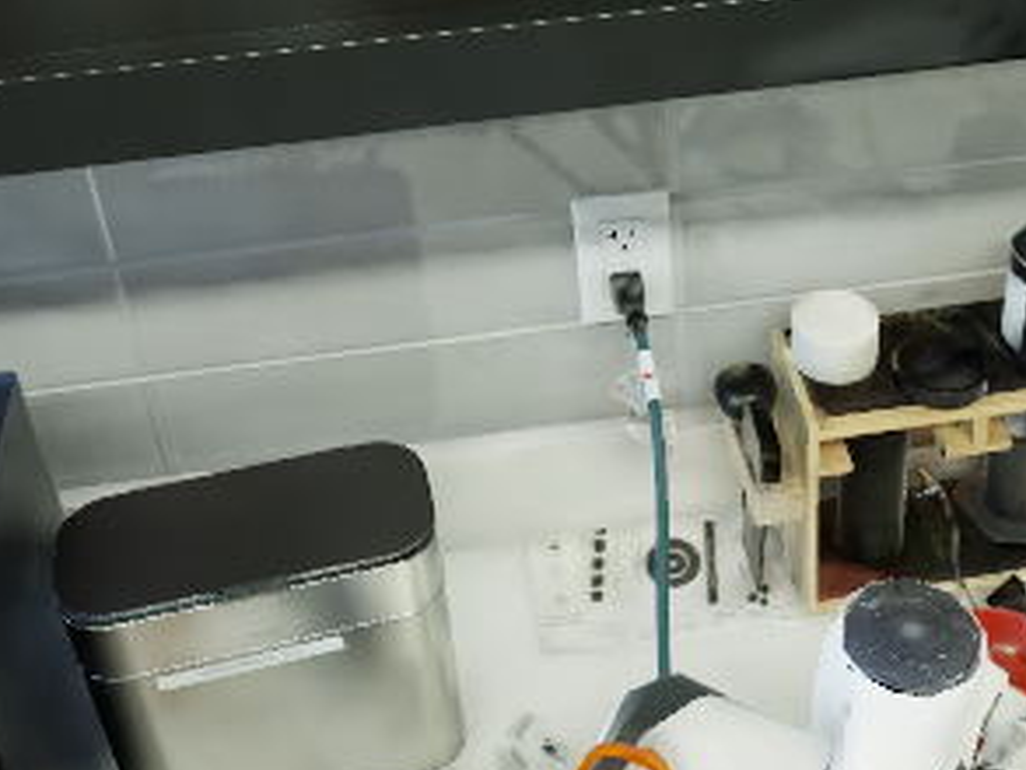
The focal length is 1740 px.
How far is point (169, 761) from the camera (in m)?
1.17
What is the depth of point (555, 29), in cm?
78.5
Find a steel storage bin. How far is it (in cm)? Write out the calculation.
Pixel: (278, 649)
Edge pixels: (84, 678), (447, 591)
Span in pixels = sqrt((447 - 84)**2 + (678 - 591)**2) = 373 px
Physical span ~ 23.6 cm
Depth = focal length * physical span / span in pixels = 1740 * 23.6 / 373 = 110.1 cm
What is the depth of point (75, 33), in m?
0.79
